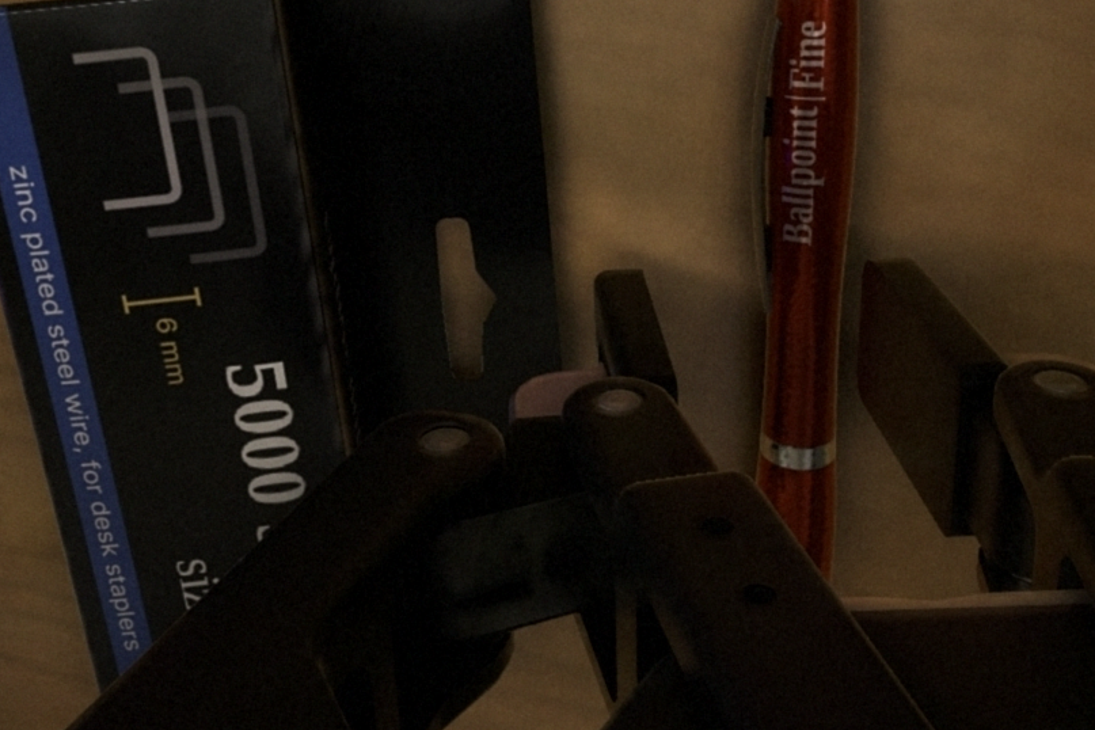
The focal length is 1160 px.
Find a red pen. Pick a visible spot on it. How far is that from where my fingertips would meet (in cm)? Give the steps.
Where the fingertips would meet: at (750, 323), depth ≈ 16.8 cm
Red pen: at (795, 247), depth ≈ 16.9 cm
Forward = object depth - fingertip depth = 16.9 - 16.8 = 0.1 cm
Right of the fingertips ≈ 0.7 cm
Down from the fingertips ≈ -1.1 cm
Straight-line distance = √(forward² + right² + down²) = √(0.1² + 0.7² + (-1.1)²) = 1.3 cm
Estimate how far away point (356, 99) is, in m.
0.169
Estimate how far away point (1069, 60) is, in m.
0.174
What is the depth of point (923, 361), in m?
0.141
